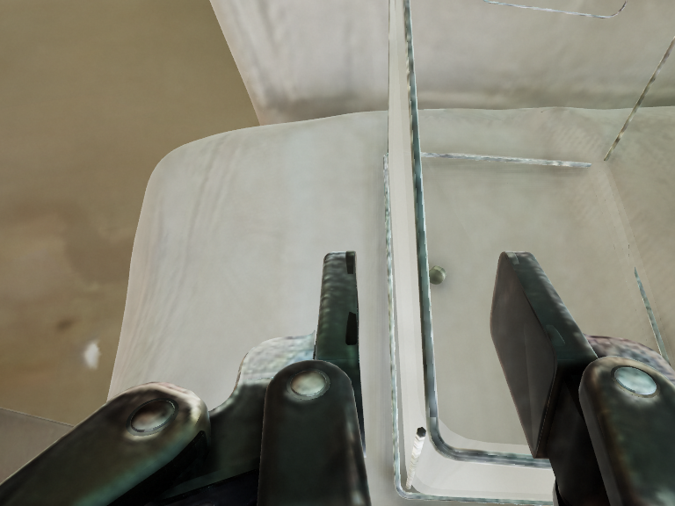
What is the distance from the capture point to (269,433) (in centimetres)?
5.5

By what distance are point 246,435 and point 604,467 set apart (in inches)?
1.70

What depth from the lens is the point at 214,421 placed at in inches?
2.53

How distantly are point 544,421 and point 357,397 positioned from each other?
3.0 cm

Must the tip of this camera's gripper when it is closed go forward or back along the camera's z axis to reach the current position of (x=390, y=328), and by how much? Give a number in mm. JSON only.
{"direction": "forward", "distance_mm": 127}

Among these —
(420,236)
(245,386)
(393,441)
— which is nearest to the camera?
(245,386)

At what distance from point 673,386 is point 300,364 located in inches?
1.94

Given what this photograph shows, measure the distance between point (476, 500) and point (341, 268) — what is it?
6.05 inches

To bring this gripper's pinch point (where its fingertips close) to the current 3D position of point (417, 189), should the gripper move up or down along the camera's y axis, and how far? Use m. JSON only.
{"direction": "up", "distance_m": 0.026}

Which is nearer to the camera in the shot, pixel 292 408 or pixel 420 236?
pixel 292 408

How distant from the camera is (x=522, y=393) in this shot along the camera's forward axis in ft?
0.274

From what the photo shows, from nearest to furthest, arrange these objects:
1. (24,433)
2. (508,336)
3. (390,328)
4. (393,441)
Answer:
(508,336) → (393,441) → (390,328) → (24,433)

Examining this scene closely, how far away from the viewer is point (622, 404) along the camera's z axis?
5.5 cm

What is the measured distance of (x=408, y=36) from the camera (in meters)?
0.158

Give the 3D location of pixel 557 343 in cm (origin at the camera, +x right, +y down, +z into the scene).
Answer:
(3.4, 1.4, 7.0)

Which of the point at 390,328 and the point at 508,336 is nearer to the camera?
the point at 508,336

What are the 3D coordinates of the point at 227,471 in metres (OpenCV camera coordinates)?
(-0.013, 0.026, 0.057)

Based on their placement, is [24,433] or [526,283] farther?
[24,433]

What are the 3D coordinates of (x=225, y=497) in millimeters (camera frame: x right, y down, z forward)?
(-13, 30, 58)

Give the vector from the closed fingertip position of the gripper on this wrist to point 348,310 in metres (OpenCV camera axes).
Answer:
(-0.019, 0.001, -0.026)

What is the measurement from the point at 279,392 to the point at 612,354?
0.169 feet

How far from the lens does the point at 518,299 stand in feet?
0.284

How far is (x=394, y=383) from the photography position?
219mm

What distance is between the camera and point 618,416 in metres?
0.054

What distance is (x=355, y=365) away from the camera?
7.0 cm

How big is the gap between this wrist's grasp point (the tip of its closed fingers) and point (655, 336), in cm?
19.3

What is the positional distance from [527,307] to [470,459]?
0.122ft
